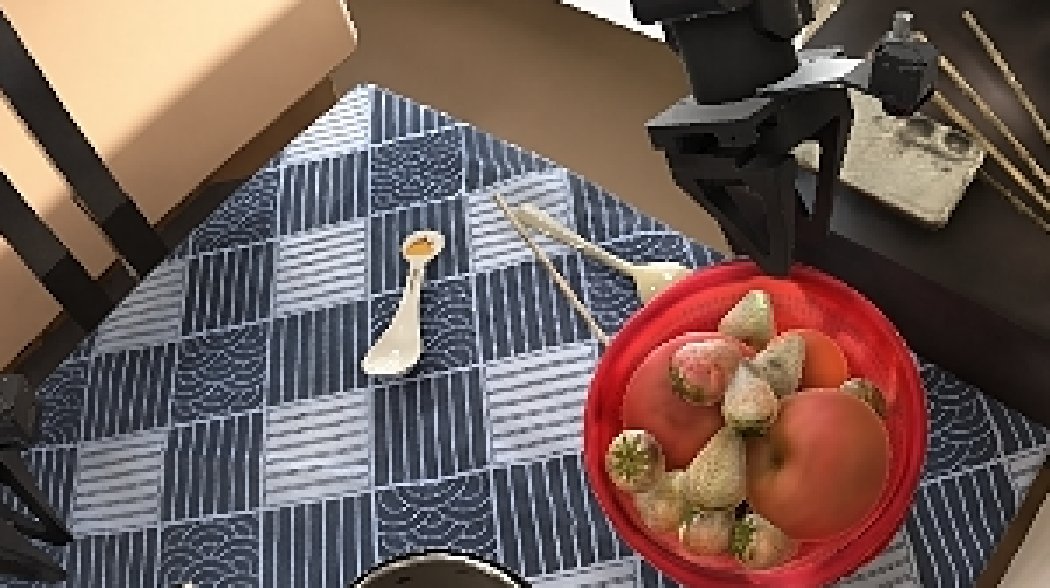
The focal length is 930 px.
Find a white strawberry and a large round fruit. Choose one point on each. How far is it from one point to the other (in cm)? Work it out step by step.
White strawberry: at (712, 470), depth ≈ 44.7 cm
Large round fruit: at (848, 453), depth ≈ 42.5 cm
Difference in the image plane ≈ 6.4 cm
Depth difference = 44.7 − 42.5 = 2.2 cm
Straight-line distance = √(difference in the image plane² + depth difference²) = √(6.4² + 2.2²) = 6.8 cm
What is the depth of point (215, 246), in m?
0.71
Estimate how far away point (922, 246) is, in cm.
53.0
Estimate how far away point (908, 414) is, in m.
0.46
